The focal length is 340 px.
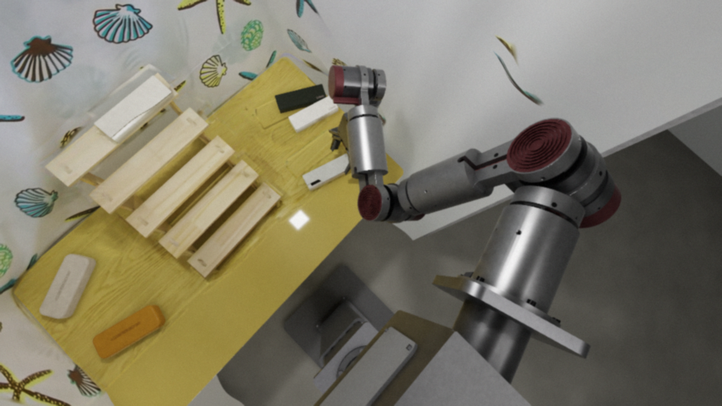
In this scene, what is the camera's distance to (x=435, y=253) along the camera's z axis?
1.81m

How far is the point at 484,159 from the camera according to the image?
0.53m

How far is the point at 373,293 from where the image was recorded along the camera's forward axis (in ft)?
5.49

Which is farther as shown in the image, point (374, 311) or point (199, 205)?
point (374, 311)

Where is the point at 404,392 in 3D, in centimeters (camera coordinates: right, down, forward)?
(4.2, 18.5, 32.9)

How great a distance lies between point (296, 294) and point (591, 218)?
1.43m

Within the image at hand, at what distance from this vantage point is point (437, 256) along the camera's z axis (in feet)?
5.92

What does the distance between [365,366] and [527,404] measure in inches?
8.69

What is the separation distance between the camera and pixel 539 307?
1.353 feet

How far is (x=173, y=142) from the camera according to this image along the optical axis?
81.0 cm

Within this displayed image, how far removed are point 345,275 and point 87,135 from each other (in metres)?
1.19

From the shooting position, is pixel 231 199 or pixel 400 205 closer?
pixel 400 205

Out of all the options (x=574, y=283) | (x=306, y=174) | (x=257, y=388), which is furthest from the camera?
(x=574, y=283)

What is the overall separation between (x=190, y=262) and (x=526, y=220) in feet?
2.78

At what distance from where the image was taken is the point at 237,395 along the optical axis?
1.55 metres

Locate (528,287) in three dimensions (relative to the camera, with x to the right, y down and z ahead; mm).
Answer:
(206, 103, 413)

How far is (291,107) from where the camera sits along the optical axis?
3.568 ft
